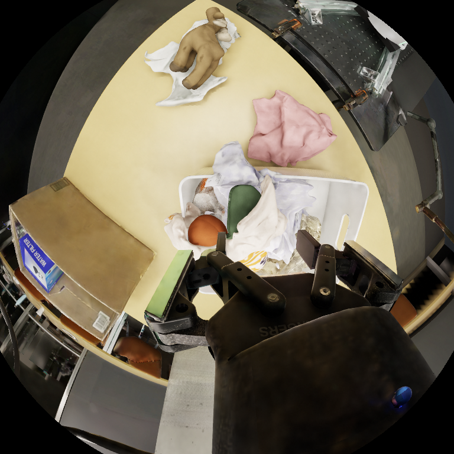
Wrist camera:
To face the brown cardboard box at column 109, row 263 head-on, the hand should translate 35.9 centimetres left and 17.4 centimetres down.
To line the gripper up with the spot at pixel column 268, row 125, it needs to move 6.2 centimetres right.
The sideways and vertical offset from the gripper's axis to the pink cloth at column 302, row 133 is 12.6 centimetres right and 14.0 centimetres up.
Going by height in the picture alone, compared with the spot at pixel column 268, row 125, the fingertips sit lower.
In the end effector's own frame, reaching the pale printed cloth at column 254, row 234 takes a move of 1.2 centimetres right, 4.6 centimetres down and 10.7 centimetres forward.
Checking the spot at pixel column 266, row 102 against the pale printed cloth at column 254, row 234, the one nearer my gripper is the pale printed cloth at column 254, row 234.
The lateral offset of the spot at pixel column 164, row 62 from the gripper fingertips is 17.9 centimetres left.
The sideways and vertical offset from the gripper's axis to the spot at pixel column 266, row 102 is 5.9 centimetres right and 21.9 centimetres up.
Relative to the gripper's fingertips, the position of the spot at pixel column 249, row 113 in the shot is higher.
